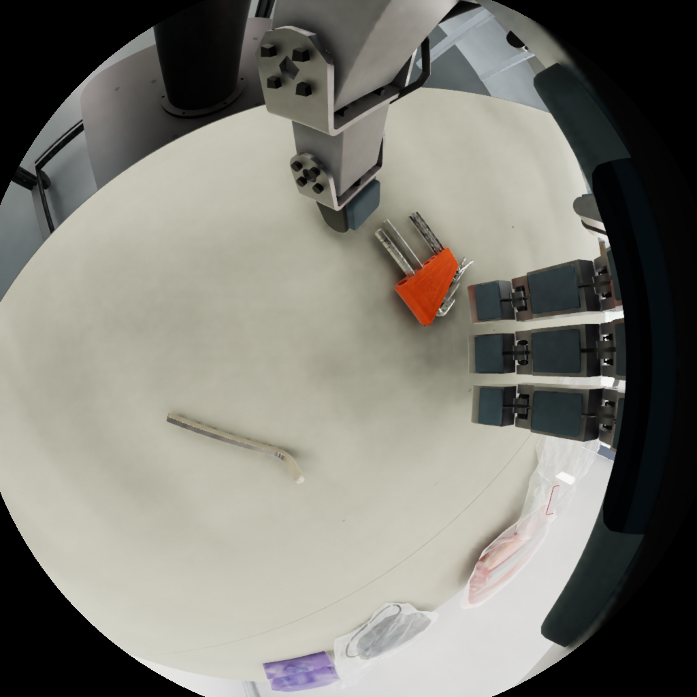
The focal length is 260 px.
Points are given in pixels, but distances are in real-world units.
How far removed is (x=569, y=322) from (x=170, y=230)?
43.2 centimetres

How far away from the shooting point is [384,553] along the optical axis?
0.200 meters

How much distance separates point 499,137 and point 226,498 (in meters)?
0.377

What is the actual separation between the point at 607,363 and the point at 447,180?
154 mm

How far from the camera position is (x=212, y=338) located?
113 mm

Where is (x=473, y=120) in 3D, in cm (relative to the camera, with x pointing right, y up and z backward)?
(11.2, 20.4, -15.0)

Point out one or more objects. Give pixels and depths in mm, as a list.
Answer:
- red package (497, 574): 231 mm
- orange hex key holder (435, 280): 148 mm
- clear plastic bag (384, 640): 213 mm
- loose hex key (198, 428): 112 mm

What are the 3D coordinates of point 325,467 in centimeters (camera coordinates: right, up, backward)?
(-1.4, -7.5, -15.2)

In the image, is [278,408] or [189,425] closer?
[189,425]

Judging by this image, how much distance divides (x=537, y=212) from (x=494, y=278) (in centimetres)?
12.7

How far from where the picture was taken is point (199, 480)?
0.121 m

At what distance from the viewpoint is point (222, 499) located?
128mm

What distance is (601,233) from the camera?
0.117 meters

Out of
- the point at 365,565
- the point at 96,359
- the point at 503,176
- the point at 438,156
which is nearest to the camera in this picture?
the point at 96,359

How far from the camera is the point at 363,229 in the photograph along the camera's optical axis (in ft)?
0.436

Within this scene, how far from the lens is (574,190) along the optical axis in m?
0.250

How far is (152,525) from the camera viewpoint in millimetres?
110

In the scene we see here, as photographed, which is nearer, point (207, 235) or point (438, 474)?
point (207, 235)
